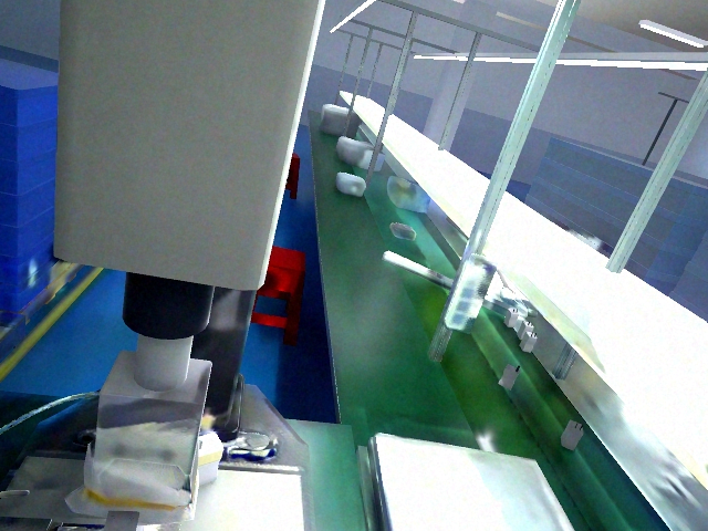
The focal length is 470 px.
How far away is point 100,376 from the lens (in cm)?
213.5

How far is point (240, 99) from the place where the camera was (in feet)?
0.905

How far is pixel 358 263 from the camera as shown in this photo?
2.073 m

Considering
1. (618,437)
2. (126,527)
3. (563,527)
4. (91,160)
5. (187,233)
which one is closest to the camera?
(91,160)

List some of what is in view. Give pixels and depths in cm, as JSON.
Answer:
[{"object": "translucent whitish block", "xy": [146, 416], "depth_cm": 39.9}, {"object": "air hose", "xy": [93, 393], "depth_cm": 76.6}]

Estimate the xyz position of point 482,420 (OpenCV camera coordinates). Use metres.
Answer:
(0.348, 0.419, 1.279)

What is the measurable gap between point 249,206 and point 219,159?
0.034 metres

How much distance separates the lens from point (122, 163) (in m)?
0.281

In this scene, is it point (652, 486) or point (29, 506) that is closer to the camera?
point (29, 506)

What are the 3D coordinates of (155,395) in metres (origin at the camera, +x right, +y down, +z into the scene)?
(-0.166, 0.109, 0.396)

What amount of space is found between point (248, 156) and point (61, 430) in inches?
25.37

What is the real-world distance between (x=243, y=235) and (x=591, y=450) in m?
1.319

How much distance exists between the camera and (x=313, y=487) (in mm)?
838

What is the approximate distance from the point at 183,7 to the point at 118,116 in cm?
7.0

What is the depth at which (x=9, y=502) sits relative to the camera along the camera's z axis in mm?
583

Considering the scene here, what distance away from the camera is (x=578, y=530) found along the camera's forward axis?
40.00 inches

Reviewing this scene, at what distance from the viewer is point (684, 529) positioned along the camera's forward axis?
110.1cm

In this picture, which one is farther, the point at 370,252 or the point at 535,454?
the point at 370,252
